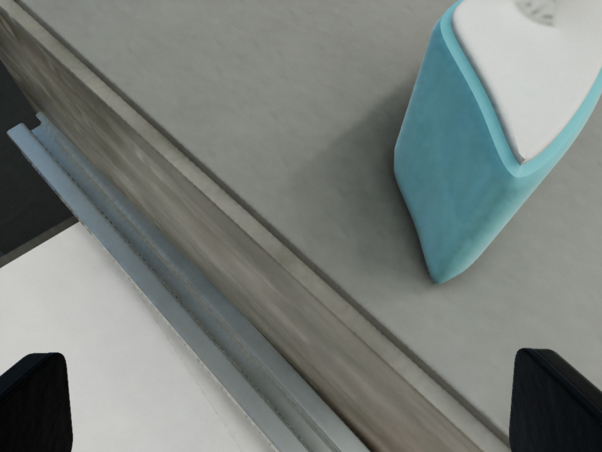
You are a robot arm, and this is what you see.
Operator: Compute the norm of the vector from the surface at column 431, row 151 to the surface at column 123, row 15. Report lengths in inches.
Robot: 6.8 inches.
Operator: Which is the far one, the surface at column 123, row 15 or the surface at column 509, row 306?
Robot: The surface at column 123, row 15.
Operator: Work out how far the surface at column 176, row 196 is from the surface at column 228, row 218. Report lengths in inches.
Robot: 2.2 inches.
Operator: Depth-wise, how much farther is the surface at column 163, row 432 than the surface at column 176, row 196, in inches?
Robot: 3.3 inches.
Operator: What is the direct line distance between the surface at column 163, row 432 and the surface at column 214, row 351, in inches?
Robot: 2.7 inches.
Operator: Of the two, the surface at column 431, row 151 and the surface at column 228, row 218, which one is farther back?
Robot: The surface at column 228, row 218.
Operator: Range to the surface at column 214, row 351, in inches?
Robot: 12.6 inches.
